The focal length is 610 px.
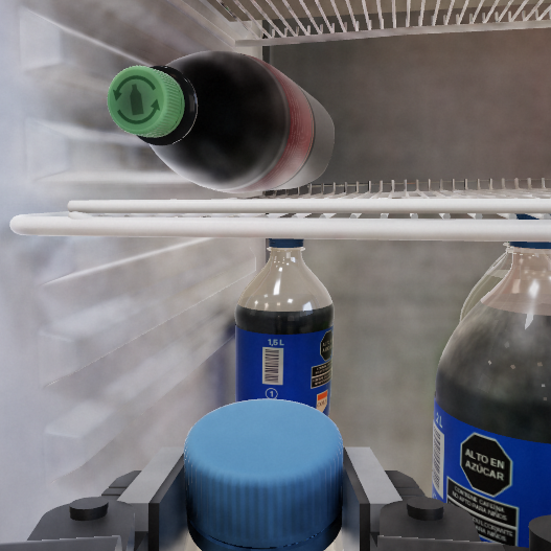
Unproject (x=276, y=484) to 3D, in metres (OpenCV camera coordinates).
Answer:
(0.000, 0.034, 0.100)

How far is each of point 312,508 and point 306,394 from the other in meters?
0.40

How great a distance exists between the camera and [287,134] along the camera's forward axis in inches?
13.93

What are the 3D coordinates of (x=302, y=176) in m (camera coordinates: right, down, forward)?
(0.021, -0.075, 0.459)

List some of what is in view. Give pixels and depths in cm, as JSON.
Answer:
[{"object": "green capped bottle", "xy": [226, 111], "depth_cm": 29.8}, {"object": "cola bottle", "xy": [268, 335], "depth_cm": 48.5}, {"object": "white wire shelf", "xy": [108, 220], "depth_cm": 22.0}]

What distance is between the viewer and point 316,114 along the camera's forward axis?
1.421 ft

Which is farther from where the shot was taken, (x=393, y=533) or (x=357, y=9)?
(x=357, y=9)

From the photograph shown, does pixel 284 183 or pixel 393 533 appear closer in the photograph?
pixel 393 533

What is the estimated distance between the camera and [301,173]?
441mm

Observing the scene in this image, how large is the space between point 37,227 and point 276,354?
0.29 m

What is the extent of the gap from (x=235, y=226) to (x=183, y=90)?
95 mm

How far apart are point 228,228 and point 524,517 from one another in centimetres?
16.8

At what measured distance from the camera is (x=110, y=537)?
62 millimetres

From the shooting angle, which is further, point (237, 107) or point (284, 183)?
point (284, 183)

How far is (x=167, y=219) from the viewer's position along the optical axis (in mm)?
216

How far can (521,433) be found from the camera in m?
0.24

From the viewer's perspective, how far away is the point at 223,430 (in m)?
0.11

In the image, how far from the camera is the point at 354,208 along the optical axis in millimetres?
202
